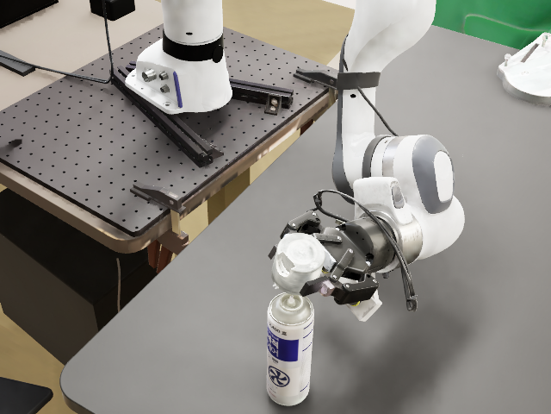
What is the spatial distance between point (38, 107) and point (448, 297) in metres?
0.899

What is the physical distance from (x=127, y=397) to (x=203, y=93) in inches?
25.07

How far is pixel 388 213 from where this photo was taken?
108.2 cm

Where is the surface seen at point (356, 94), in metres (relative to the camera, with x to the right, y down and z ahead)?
(0.119, -0.165, 1.180)

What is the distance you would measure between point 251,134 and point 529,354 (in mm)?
668

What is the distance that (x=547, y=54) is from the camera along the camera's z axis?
1.807 m

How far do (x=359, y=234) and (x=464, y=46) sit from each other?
0.988m

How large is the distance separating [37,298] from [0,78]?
544 millimetres

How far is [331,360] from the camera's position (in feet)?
3.847

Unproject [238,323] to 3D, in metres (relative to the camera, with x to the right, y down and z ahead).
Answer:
(-0.057, 0.176, 1.225)

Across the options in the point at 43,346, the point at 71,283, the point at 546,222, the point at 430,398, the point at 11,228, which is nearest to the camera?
the point at 430,398

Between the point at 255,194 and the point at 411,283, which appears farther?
the point at 255,194

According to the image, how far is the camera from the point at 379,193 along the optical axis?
1.084 metres

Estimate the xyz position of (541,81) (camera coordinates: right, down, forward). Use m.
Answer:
(0.569, -0.268, 1.722)

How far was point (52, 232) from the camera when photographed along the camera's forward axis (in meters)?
1.889

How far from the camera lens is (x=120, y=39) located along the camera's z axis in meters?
1.872

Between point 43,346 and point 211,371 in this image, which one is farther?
point 43,346

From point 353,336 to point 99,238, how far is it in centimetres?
47.3

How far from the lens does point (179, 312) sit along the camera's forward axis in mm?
1239

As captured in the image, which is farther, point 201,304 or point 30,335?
point 30,335

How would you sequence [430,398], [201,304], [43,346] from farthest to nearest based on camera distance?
[43,346], [201,304], [430,398]

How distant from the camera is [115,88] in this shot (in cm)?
168.4

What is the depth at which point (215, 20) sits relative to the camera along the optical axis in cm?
146.4
